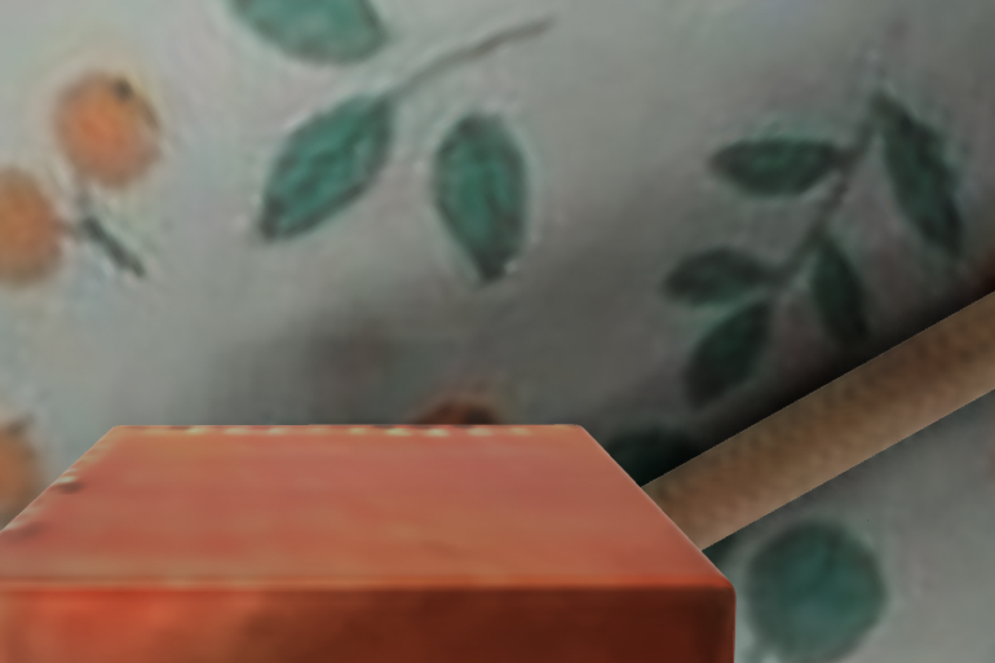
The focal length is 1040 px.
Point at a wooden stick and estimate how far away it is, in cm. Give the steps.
Pixel: (866, 401)
Edges: (832, 381), (873, 455)
Size in the image = √((873 - 832)² + (455 - 381)²) = 85 px
Real size ≈ 1.6 cm
Distance from the camera = focal length × real size / size in the image = 1040 × 1.6 / 85 = 19.6 cm
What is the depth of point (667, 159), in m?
0.214
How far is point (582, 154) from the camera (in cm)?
21.4
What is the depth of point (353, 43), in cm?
21.3
